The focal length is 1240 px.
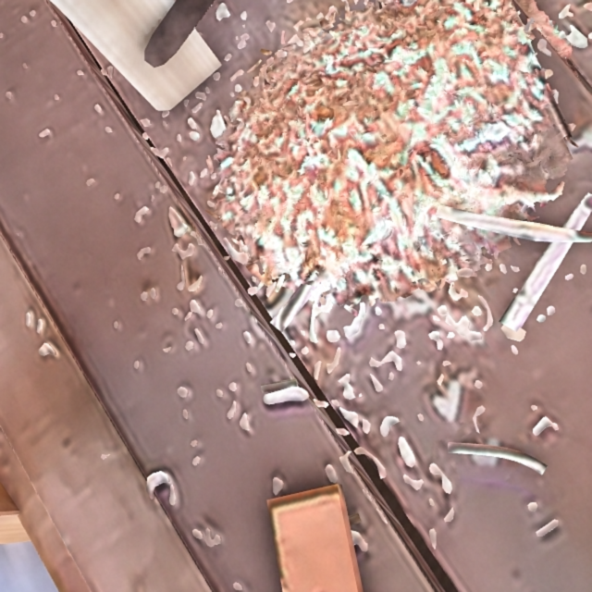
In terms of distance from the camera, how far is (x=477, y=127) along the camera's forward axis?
61.0cm

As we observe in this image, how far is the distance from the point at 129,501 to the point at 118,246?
5.29 inches

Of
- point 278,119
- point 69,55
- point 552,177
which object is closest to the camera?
point 552,177

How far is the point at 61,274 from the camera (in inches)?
26.27

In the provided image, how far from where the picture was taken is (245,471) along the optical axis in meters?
0.62

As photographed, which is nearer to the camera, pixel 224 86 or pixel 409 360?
pixel 409 360

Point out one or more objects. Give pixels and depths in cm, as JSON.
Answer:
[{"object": "splinter", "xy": [525, 303], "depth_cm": 59.8}]

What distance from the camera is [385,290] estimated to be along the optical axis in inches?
24.41

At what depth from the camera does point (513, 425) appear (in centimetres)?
59.2

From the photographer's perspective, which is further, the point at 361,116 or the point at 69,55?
the point at 69,55

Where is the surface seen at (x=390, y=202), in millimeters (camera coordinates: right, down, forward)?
(47, -46, 615)

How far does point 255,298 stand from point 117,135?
11.6 centimetres

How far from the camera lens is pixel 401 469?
603mm

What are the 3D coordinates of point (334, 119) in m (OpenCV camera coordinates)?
(0.019, -0.089, 0.629)

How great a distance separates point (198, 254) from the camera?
2.131 ft

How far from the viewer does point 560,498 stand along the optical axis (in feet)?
1.91

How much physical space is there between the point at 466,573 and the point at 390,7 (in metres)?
0.29

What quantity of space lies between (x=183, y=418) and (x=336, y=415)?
83mm
